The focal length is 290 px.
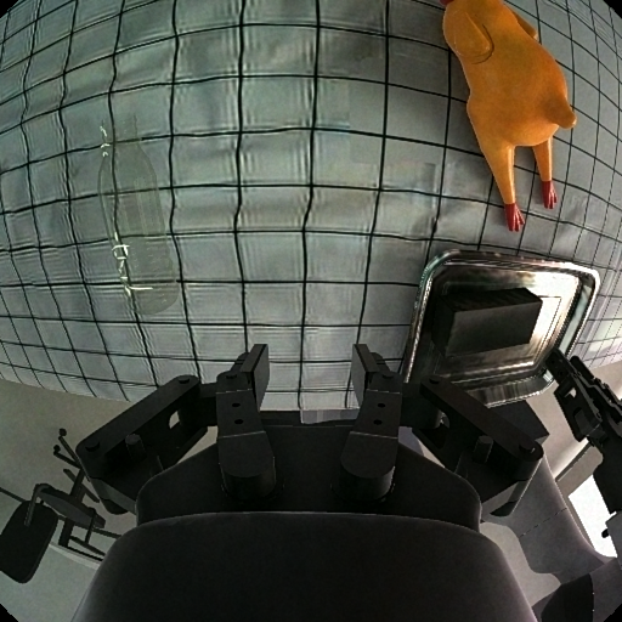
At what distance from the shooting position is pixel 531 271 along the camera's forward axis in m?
0.228

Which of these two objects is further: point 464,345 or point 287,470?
point 464,345

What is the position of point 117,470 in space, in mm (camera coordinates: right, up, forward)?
(-56, -46, 63)

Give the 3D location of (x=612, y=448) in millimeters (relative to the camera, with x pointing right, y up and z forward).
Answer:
(234, -107, 122)

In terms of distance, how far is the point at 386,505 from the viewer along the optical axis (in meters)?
0.052

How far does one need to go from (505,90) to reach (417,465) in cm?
19.1

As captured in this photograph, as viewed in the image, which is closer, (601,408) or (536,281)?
(601,408)

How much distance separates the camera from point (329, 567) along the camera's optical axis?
19 mm

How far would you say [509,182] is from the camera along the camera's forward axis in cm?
17.2

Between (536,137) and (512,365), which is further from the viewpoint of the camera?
(512,365)

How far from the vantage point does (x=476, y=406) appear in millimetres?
86

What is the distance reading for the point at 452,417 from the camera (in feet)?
0.284

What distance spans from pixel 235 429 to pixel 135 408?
0.042m

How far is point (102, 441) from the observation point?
0.065m

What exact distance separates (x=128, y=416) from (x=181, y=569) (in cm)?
7.7

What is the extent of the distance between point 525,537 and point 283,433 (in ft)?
1.868

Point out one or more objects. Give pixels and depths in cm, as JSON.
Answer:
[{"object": "rubber chicken", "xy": [514, 95], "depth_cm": 10.7}, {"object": "black box", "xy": [459, 314], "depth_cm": 20.7}, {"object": "clear bottle", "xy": [129, 242], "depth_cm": 15.3}]

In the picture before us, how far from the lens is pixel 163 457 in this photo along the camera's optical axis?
0.084m
